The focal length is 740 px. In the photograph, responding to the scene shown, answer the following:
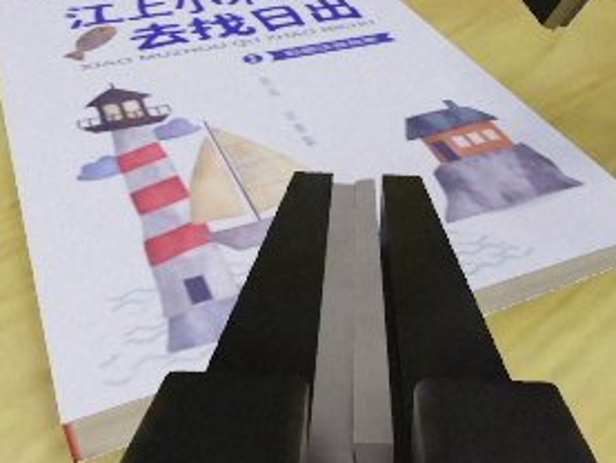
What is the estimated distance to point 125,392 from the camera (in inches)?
5.54

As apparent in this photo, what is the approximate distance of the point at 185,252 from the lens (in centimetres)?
16.9

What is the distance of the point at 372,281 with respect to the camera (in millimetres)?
53

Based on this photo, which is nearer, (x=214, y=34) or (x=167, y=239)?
(x=167, y=239)

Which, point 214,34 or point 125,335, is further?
point 214,34

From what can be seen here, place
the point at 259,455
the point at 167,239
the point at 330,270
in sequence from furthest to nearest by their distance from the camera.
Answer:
the point at 167,239 > the point at 330,270 > the point at 259,455

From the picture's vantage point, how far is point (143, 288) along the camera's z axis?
0.528ft

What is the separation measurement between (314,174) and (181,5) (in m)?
0.214

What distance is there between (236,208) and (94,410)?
0.062 m

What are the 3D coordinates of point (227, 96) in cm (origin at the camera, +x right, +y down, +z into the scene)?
(-2.4, -4.1, 22.1)

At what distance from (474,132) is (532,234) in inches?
1.77

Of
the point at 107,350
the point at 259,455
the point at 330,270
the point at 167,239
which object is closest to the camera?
the point at 259,455

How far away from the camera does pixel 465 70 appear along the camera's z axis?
23.7 centimetres

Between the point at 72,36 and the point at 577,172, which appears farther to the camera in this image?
the point at 72,36

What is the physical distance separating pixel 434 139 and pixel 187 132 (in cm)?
6.9

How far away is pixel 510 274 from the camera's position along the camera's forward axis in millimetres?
165

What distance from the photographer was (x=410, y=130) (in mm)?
209

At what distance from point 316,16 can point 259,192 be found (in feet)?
0.346

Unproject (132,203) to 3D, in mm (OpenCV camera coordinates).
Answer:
(-43, -7, 182)

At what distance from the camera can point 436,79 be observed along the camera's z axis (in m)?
0.232

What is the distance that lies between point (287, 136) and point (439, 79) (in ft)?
0.194

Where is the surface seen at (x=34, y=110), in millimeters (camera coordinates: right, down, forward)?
(-78, -35, 213)

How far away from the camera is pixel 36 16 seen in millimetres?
259
